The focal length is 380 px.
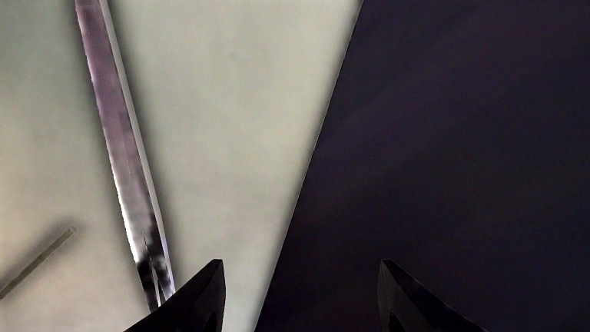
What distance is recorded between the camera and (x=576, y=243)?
0.16 m

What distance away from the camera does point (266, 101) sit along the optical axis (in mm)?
143

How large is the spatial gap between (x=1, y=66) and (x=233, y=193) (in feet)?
0.31

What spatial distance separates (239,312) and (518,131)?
14.1 centimetres

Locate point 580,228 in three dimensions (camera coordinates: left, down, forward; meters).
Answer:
(-0.118, 0.026, 0.158)

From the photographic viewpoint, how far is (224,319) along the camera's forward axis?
181 mm

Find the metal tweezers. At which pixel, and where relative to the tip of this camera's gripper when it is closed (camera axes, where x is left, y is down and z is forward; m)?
(103,38), offset (0.066, -0.076, 0.012)

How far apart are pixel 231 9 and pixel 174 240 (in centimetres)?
9.7

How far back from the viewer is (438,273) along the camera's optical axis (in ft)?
0.55

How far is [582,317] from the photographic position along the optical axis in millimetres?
175

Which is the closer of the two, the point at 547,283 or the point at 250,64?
the point at 250,64

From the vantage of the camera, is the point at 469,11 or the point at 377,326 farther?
the point at 377,326

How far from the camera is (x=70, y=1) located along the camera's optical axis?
130 millimetres

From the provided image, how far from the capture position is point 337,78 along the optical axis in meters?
0.14

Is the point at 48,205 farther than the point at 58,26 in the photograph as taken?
Yes

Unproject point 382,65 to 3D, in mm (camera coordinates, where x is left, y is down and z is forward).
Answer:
(-31, -35, 135)

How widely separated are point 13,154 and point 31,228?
33 mm

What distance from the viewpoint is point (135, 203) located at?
15.0cm
